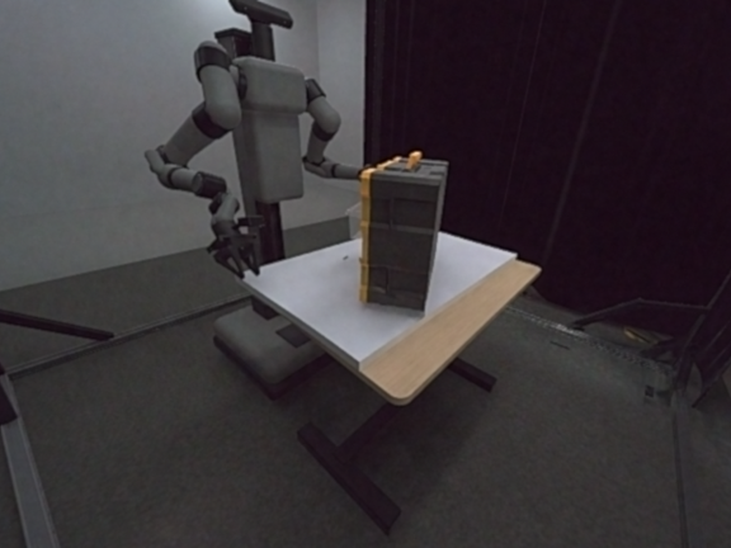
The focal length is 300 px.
Q: What's the distance from my viewpoint to the point at (4, 346)? Tell me briefly.
A: From where the picture was taken, the point at (4, 346) is about 153 centimetres away.
Q: camera to the point at (645, 213) longer than camera to the point at (179, 156)? (Y/N)
A: Y
Q: distance the point at (179, 156) and the point at (512, 341)
Tell me briefly.
A: Between the point at (179, 156) and the point at (512, 341), the distance is 161 centimetres.
Q: At what distance from the camera does the point at (359, 359) appear? Tell me briefly.
A: The point at (359, 359) lies at roughly 56 centimetres from the camera.
